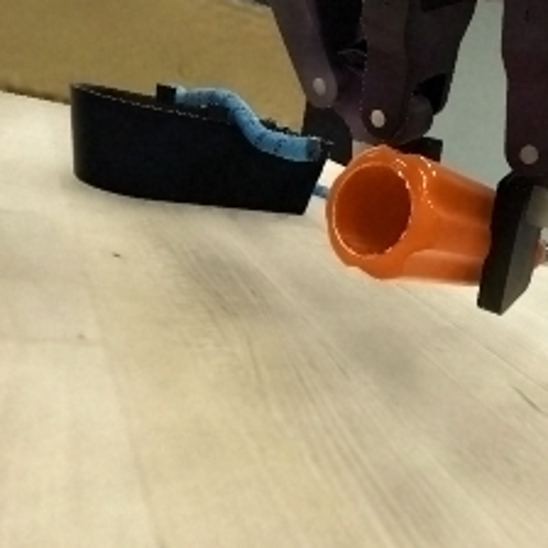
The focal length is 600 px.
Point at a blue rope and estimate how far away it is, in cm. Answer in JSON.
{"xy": [265, 135], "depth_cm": 35.0}
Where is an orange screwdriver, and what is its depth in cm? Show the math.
Position in the image: (426, 211)
Edge pixels: (392, 280), (426, 159)
Size in pixels = sqrt((426 - 392)**2 + (280 - 159)**2) = 126 px
Real size ~ 2.6 cm
Distance = focal length * real size / size in pixels = 600 * 2.6 / 126 = 12.4 cm
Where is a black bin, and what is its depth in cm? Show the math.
Position in the image: (206, 157)
Edge pixels: (71, 131), (324, 163)
Size in pixels = sqrt((324 - 71)**2 + (163 - 131)**2) = 255 px
Real size ~ 17.3 cm
Distance = focal length * real size / size in pixels = 600 * 17.3 / 255 = 40.7 cm
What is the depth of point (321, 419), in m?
0.184
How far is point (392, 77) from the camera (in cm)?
14.3
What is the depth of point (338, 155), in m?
1.643
